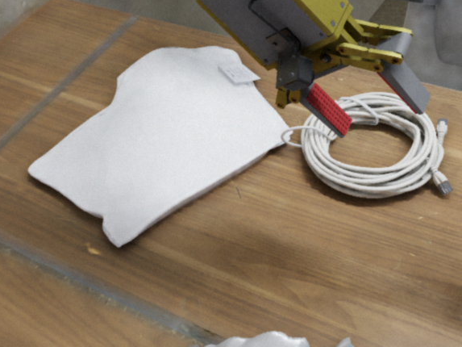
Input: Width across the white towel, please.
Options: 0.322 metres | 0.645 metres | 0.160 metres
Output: 0.322 metres
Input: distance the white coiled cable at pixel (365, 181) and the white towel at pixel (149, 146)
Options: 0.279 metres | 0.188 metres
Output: 0.279 metres
